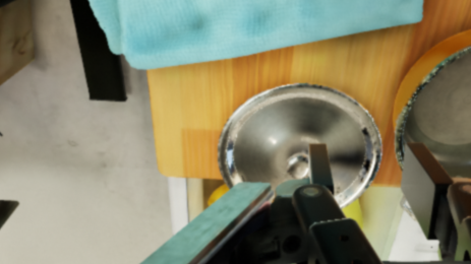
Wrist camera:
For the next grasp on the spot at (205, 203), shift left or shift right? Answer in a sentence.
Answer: The spot at (205, 203) lies to the gripper's left.
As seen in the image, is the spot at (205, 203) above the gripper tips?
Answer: No.
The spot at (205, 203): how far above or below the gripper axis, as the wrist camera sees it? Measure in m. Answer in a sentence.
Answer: According to the wrist camera, the spot at (205, 203) sits relative to the claw's center line at 0.13 m down.
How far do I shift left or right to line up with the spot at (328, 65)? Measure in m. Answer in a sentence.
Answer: The sideways correction needed to align the end effector with the spot at (328, 65) is 0.01 m left.
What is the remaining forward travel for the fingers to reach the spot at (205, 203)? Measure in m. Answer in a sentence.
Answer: The approach-axis offset between the TCP and the spot at (205, 203) is 0.17 m.
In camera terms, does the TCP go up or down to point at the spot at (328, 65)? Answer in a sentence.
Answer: In image space, the end effector points at the spot at (328, 65) after moving up.
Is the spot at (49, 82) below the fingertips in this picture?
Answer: No.
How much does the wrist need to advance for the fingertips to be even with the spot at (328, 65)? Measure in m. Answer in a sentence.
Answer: Depth-wise, along the approach, the spot at (328, 65) lies in front of the fingers by 0.07 m.
